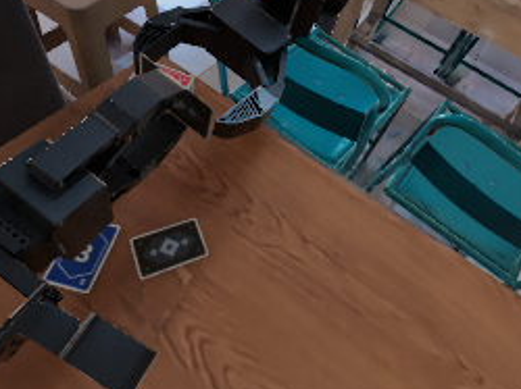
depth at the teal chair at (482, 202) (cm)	65.2
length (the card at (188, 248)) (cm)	8.3
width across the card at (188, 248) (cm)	5.2
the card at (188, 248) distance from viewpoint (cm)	48.0
